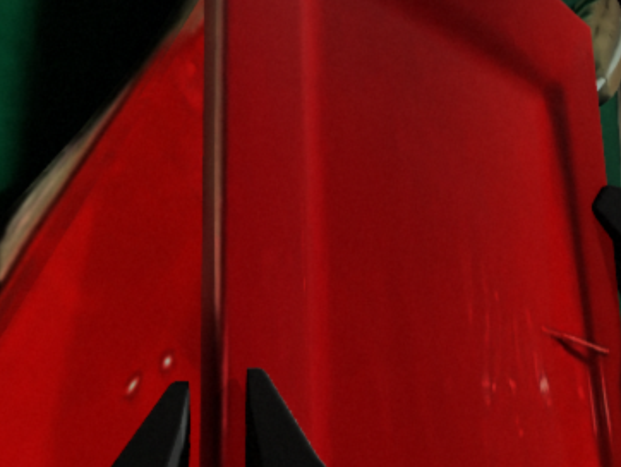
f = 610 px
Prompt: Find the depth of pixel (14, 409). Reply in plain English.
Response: The scene depth at pixel (14, 409) is 10 centimetres.

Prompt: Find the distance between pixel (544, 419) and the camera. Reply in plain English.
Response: The camera sees pixel (544, 419) at a depth of 25 centimetres.

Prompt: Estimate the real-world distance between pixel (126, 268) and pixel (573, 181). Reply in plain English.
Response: The real-world distance between pixel (126, 268) and pixel (573, 181) is approximately 22 centimetres.

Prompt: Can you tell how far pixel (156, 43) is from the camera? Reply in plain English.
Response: The distance between the lens and pixel (156, 43) is 13 centimetres.

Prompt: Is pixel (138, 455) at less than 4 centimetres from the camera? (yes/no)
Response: No

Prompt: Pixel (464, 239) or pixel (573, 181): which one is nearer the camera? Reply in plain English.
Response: Between pixel (464, 239) and pixel (573, 181), the lens is nearest to pixel (464, 239).

